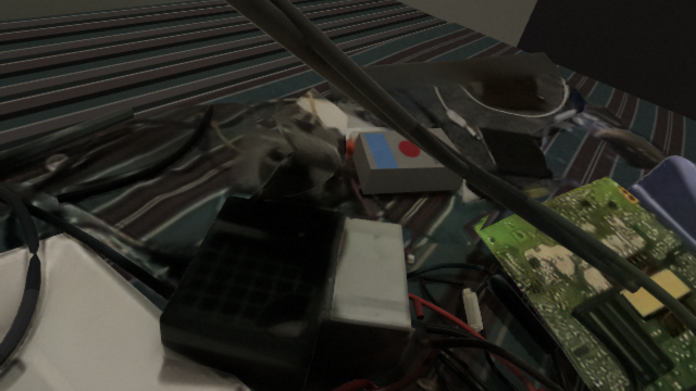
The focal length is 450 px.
Question: From the camera, how far is the power supply at (x=340, y=260)? Round it.
Answer: 11 in

Question: How far back from the lens is the point at (x=185, y=143)? Round it.
Answer: 16 in

Question: Which sits further from the lens, the point at (x=578, y=306) or the point at (x=226, y=248)?
Answer: The point at (x=578, y=306)

Question: Can you see whether the point at (x=288, y=367) or the point at (x=77, y=306) is farther from the camera?
Answer: The point at (x=77, y=306)

Question: Give the 3D distance separating the power supply at (x=340, y=260) and the point at (x=288, y=367). Round it.
Answer: 3 in

Question: Say the depth of the point at (x=230, y=219). Round it.
Answer: 11 in

